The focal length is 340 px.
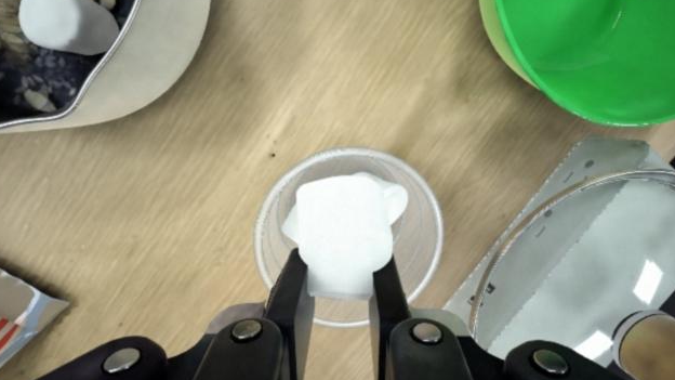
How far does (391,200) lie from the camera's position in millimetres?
193

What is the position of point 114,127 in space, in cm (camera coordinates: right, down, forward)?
(-12.8, -3.6, 20.0)

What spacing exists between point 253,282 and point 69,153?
0.131 m

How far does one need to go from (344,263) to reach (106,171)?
0.605 feet

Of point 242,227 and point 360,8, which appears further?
point 242,227

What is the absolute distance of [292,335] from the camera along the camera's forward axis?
0.069 meters

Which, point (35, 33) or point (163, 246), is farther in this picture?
point (163, 246)

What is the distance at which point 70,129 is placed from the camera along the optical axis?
0.198 meters

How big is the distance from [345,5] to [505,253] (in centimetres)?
16.1

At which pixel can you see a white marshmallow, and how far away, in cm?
(332, 213), 9.2 cm

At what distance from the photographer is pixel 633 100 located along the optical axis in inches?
6.82

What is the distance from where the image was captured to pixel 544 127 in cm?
22.4

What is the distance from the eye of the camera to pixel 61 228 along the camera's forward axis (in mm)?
211

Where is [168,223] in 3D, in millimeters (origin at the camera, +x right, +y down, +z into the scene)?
(-105, 21, 216)

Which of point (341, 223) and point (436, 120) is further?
point (436, 120)

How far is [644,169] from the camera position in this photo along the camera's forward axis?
0.161 metres

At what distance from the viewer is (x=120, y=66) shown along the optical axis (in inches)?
5.10

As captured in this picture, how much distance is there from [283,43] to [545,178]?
0.641 feet
